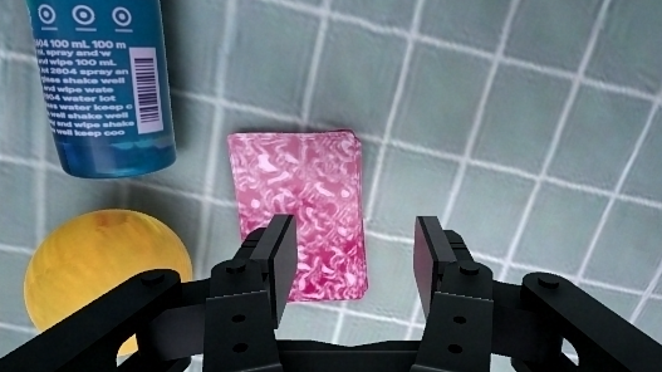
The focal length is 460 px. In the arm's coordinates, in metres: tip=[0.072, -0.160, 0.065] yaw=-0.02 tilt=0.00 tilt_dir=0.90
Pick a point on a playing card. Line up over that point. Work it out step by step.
Playing card: pixel (357, 157)
Going straight down, the gripper lands at: (357, 189)
Offset right in the picture ≈ 0.000 m
Offset up in the picture ≈ 0.015 m
Picture right, in the arm's axes = (cos(yaw), sin(yaw)) = (cos(-0.02), sin(-0.02)) = (1.000, -0.020)
Picture up, in the arm's axes = (-sin(yaw), cos(yaw)) = (0.020, 1.000)
Move = offset right × picture right + offset up × picture up = 0.000 × (1.000, -0.020) + 0.015 × (0.020, 1.000) = (0.000, 0.015) m
Goal = tip + move = (0.072, -0.160) + (0.000, 0.015) = (0.072, -0.145) m
Distance to move = √(0.000² + 0.015²) = 0.015 m
Already lined up (within 0.02 m)? 0.015 < 0.02, so yes
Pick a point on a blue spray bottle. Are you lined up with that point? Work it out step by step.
Blue spray bottle: pixel (114, 118)
Going straight down, the gripper lands at: (357, 189)
Offset right in the picture ≈ -0.090 m
Offset up in the picture ≈ 0.037 m
Picture right, in the arm's axes = (cos(yaw), sin(yaw)) = (cos(-0.02), sin(-0.02)) = (1.000, -0.020)
Picture up, in the arm's axes = (-sin(yaw), cos(yaw)) = (0.020, 1.000)
Move = offset right × picture right + offset up × picture up = -0.090 × (1.000, -0.020) + 0.037 × (0.020, 1.000) = (-0.089, 0.039) m
Goal = tip + move = (0.072, -0.160) + (-0.089, 0.039) = (-0.017, -0.121) m
Distance to move = √((-0.089)² + 0.039²) = 0.097 m
Lined up (within 0.02 m)? 0.097 ≥ 0.02, so no
